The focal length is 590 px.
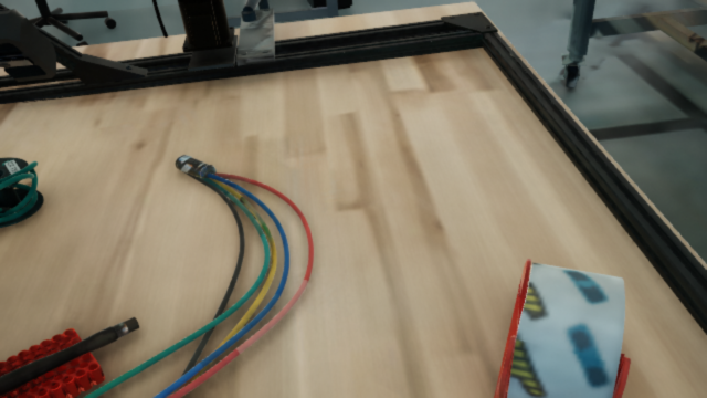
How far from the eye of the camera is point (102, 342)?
1.340 ft

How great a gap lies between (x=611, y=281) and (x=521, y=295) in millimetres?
66

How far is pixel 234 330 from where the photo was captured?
420 millimetres

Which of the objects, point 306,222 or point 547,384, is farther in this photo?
point 306,222

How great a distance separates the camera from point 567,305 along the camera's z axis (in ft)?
1.01

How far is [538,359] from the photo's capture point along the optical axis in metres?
0.30

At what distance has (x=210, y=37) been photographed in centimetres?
75.0

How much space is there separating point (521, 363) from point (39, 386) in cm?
30.3

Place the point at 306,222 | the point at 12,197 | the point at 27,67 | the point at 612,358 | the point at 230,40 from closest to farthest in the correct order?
1. the point at 612,358
2. the point at 27,67
3. the point at 306,222
4. the point at 12,197
5. the point at 230,40

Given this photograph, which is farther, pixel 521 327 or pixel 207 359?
pixel 207 359

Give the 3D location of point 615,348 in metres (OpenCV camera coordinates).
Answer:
(0.131, 0.075, 0.294)

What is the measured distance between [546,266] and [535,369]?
0.06m

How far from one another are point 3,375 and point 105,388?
0.06 meters

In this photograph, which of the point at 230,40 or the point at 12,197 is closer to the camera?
the point at 12,197

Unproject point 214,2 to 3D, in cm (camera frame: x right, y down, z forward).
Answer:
(-17.5, -24.8, 74.2)

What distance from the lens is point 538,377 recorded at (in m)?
0.31

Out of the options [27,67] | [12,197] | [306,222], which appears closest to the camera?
[27,67]

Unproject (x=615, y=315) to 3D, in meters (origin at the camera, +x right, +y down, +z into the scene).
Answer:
(0.135, 0.060, 0.302)

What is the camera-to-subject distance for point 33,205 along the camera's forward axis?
0.57 m

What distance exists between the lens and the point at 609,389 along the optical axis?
0.29 m

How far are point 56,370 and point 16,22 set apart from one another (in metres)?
0.23

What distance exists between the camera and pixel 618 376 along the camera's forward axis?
0.30m

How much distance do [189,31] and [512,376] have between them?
0.62 meters
